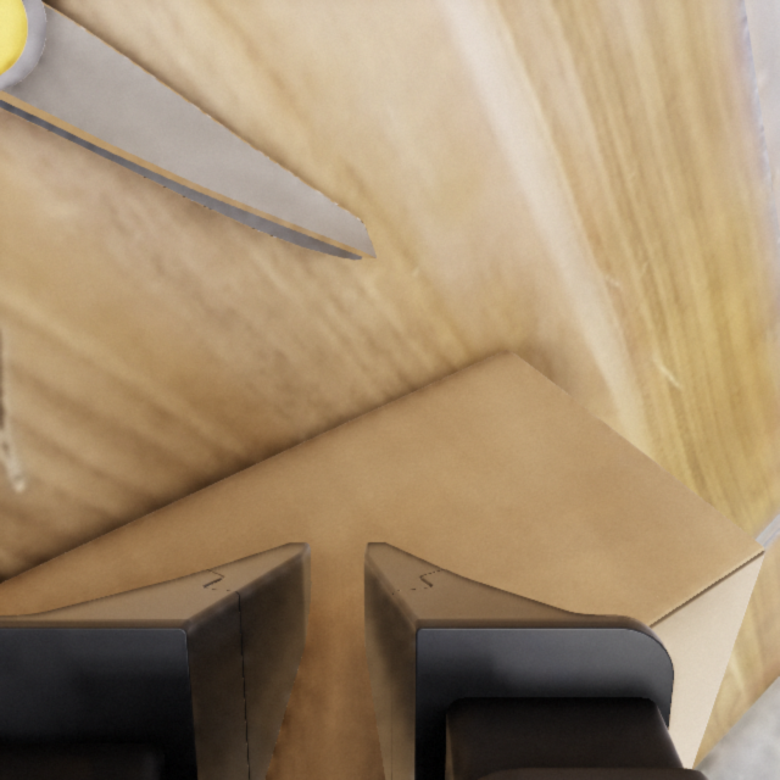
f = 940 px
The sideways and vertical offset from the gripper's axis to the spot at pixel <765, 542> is 20.3 centimetres to the right and 13.7 centimetres down.
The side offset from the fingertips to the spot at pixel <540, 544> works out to 4.2 centimetres to the right.
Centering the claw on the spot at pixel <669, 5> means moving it 7.7 centimetres to the right and 10.4 centimetres up.
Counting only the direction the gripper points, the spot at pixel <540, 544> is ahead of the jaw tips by 2.3 centimetres.
